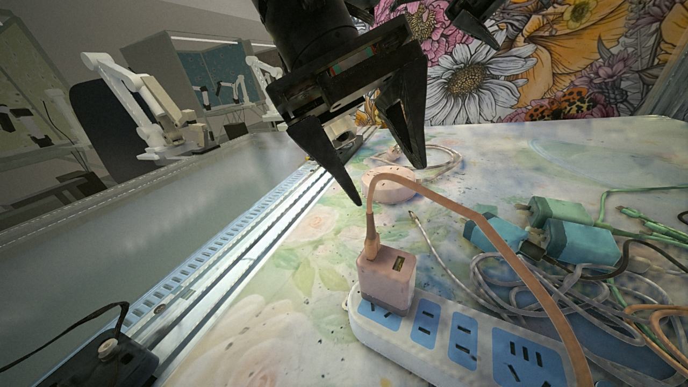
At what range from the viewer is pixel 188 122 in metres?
0.750

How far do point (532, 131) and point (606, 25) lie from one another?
29.5 centimetres

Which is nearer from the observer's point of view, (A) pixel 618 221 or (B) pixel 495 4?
(A) pixel 618 221

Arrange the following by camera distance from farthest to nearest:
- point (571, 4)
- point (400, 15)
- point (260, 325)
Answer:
point (571, 4) > point (260, 325) > point (400, 15)

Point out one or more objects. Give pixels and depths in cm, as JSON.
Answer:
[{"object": "round socket cord", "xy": [438, 147], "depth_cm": 50.9}, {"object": "green charging cable", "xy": [601, 212], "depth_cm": 24.8}, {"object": "orange charging cable", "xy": [540, 292], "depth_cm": 6.7}, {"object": "green plug", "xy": [544, 209], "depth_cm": 22.9}, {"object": "pink plug", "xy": [386, 282], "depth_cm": 13.8}]

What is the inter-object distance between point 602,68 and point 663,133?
24.0 cm

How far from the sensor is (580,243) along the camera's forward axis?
0.619 ft

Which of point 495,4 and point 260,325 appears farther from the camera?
point 495,4

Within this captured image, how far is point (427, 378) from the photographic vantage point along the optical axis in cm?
13.6

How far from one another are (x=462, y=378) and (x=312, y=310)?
0.128 m

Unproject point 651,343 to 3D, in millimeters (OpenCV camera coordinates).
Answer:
(198, 97, 129)

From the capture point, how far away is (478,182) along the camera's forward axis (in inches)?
13.74

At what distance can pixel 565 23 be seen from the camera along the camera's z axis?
0.512 m

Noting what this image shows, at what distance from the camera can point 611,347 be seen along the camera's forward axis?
0.143 m

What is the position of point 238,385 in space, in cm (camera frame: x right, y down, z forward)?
(-8.1, 14.8, 15.5)

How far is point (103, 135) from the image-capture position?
1.057 meters

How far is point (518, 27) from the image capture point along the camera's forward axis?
54.3cm

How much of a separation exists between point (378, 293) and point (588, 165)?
462 mm
